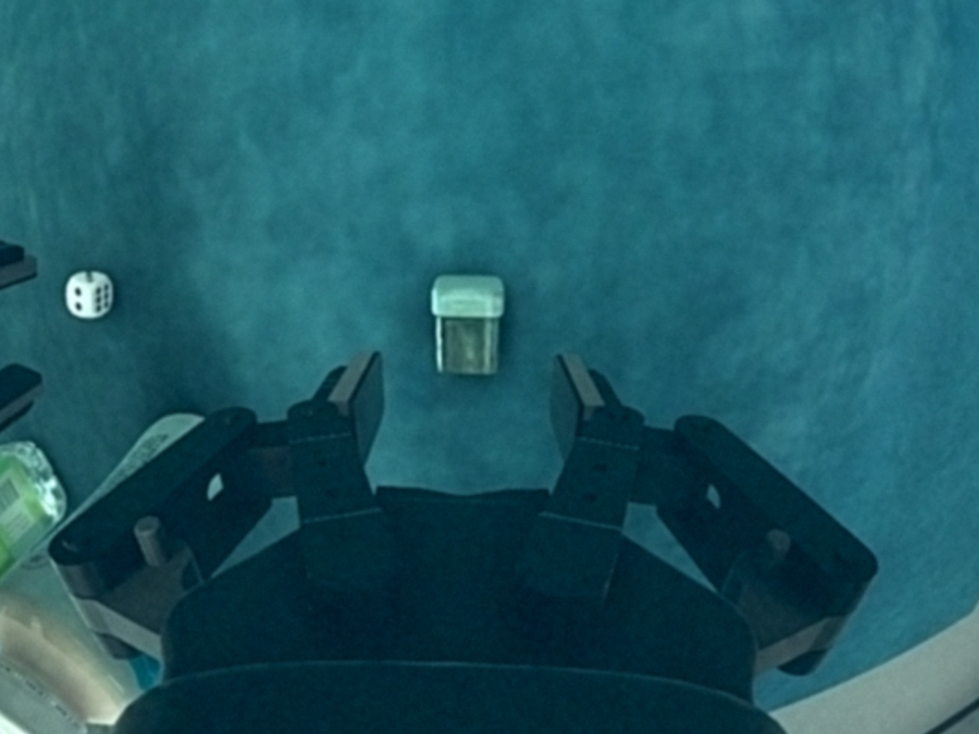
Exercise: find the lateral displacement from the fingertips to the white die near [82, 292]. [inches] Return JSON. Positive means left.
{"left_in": 6.9}
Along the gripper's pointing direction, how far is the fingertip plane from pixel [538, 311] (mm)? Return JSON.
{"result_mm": 60}
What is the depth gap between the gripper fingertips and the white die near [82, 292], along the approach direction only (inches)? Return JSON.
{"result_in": 1.6}
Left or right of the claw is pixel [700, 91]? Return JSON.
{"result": "right"}
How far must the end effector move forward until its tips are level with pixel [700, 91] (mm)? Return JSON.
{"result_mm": 60}
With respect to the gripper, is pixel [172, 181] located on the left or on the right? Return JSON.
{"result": "left"}
